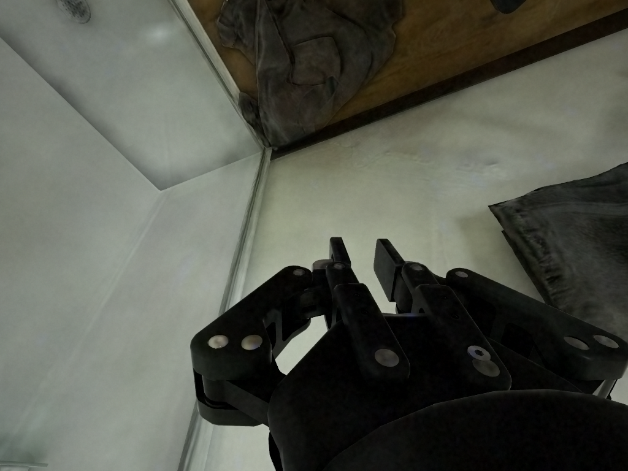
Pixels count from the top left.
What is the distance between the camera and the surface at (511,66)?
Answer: 103.3cm
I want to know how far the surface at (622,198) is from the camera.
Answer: 50.0cm
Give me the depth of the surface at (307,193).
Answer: 104.1cm
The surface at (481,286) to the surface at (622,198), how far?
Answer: 62.5cm
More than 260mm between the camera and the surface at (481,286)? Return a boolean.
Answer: false
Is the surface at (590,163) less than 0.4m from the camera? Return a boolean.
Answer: false
